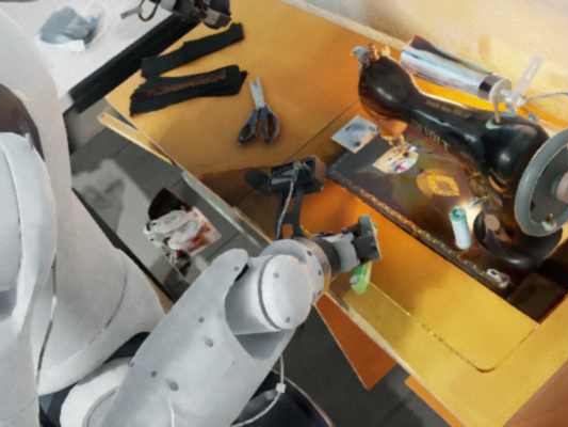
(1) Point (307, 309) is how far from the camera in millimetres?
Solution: 637 mm.
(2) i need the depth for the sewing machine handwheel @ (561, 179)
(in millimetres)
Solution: 680 mm.
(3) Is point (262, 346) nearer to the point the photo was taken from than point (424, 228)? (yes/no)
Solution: Yes.
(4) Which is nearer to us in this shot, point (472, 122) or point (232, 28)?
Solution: Point (472, 122).
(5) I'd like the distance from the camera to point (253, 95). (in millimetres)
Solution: 1224 mm.
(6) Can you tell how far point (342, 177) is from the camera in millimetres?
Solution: 1014 mm.
